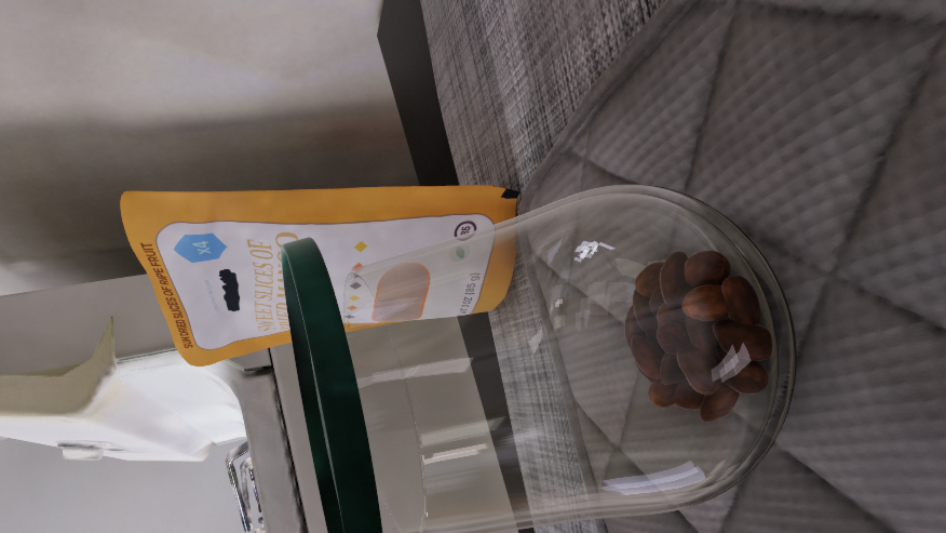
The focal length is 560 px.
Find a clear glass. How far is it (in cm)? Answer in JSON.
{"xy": [535, 356], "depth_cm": 11.4}
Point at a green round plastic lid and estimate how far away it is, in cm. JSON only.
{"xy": [332, 397], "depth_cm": 9.4}
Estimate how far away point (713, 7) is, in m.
0.15
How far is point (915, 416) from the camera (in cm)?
12.2
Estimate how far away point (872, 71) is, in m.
0.12
